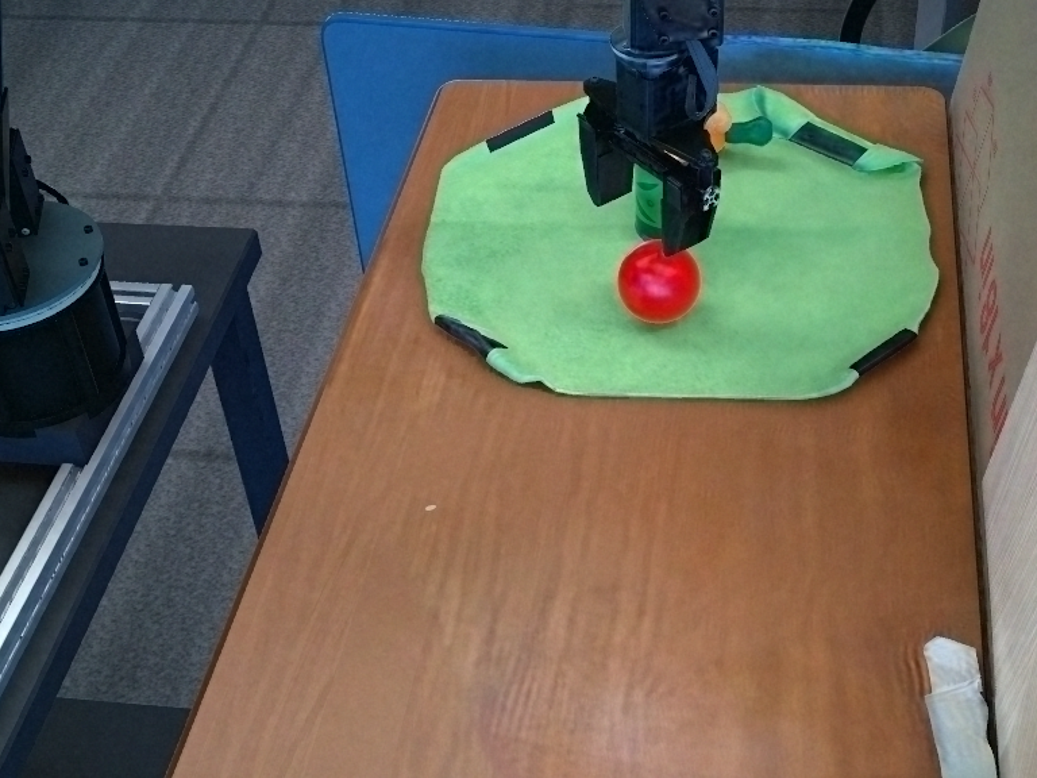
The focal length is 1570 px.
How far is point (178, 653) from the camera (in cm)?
160.9
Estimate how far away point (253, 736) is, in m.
0.676
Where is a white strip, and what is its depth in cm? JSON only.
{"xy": [966, 705], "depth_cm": 66.5}
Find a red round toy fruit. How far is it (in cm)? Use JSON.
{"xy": [646, 285], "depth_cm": 83.5}
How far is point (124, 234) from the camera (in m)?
1.015
